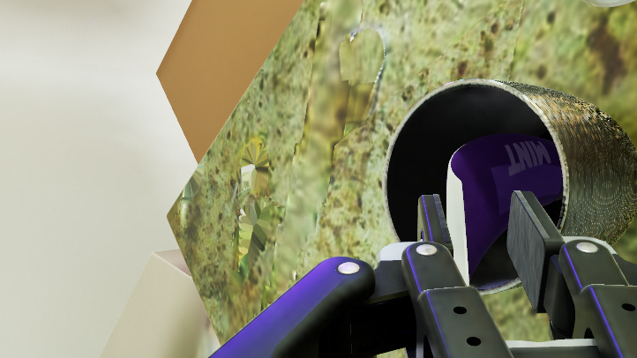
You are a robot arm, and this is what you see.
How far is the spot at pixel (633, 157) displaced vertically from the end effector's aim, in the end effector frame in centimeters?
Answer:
up: 0.2
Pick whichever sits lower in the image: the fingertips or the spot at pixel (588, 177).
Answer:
The fingertips.
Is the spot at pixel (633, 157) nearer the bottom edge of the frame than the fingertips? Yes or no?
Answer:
No.
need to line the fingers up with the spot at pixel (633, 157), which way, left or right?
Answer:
right
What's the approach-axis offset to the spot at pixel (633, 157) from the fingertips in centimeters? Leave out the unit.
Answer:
5.3
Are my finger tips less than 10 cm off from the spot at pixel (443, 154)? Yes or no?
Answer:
Yes.
